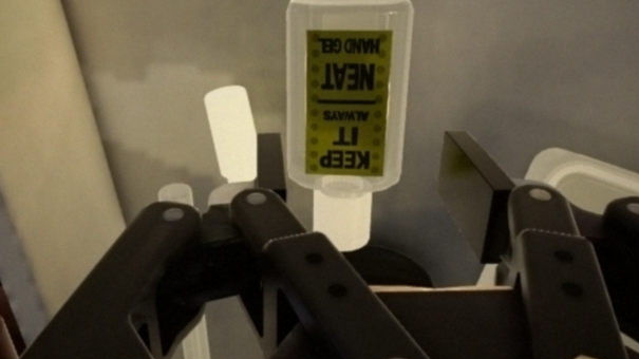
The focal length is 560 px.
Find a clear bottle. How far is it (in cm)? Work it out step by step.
Pixel: (354, 119)
Edges: (287, 95), (406, 95)
Size in pixels = 406 − 287 = 119 px
Physical size ≈ 4.1 cm
Distance from the camera = focal length × physical size / size in pixels = 560 × 4.1 / 119 = 19.3 cm
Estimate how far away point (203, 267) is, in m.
0.121
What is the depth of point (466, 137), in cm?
16.2
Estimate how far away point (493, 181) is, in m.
0.138
